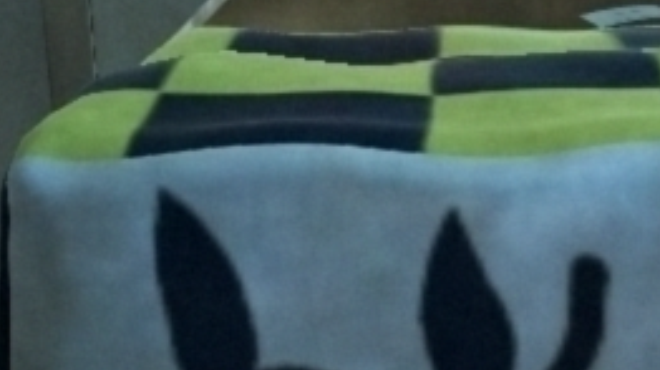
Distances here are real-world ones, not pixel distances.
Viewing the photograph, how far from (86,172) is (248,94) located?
1.9 cm

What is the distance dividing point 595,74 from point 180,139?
0.134 feet

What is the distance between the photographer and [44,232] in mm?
111

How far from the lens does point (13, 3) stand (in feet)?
0.974

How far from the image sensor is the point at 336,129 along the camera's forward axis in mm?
109

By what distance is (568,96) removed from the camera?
0.115 m

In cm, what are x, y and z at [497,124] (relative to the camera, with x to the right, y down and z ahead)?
(1.5, -0.5, 11.1)

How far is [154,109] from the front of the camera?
0.119 metres

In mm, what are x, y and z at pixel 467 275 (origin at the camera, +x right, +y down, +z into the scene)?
(12, 8, 106)

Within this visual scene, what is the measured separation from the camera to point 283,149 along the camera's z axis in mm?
107

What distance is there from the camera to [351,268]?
0.107m

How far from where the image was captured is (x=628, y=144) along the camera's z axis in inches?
4.09

